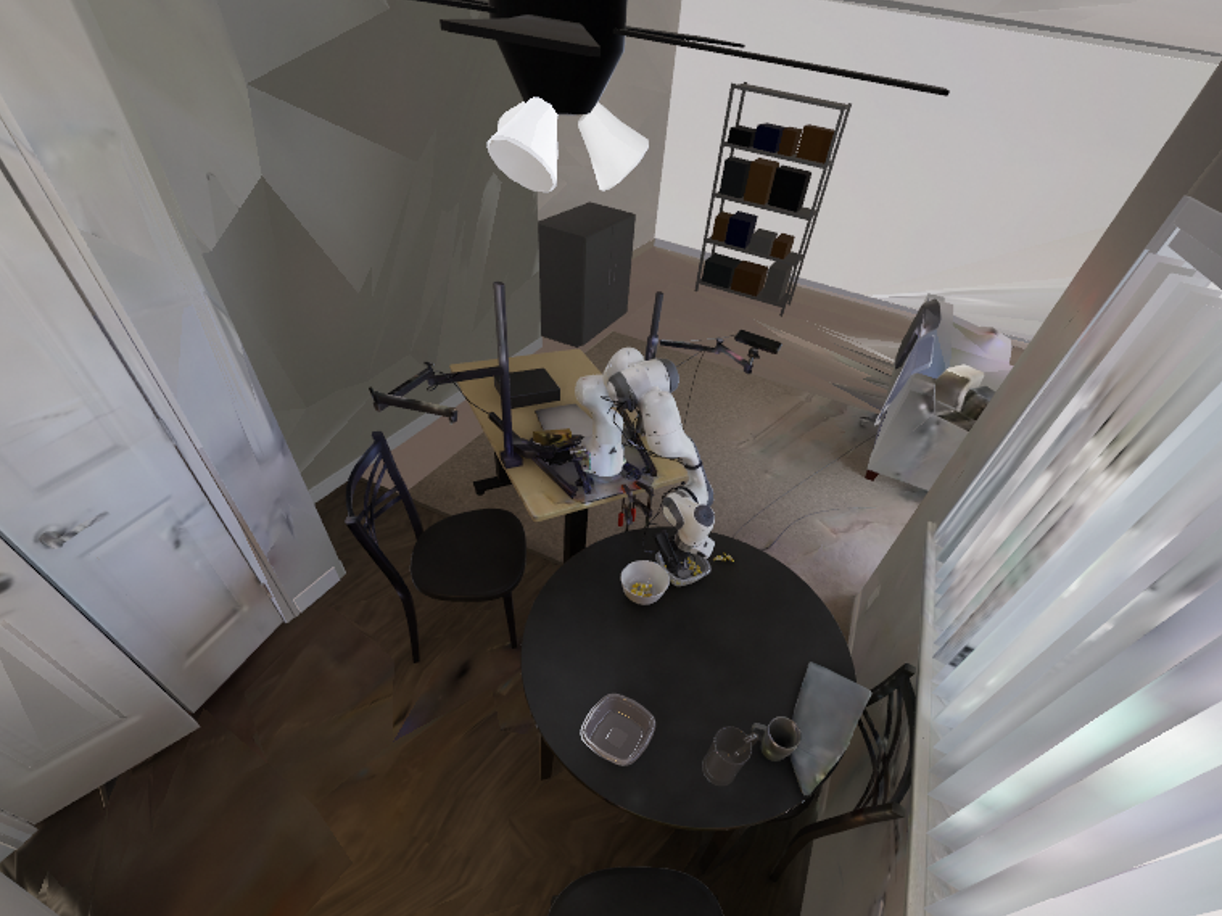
| width of the empty clear plastic container | 0.18 meters |
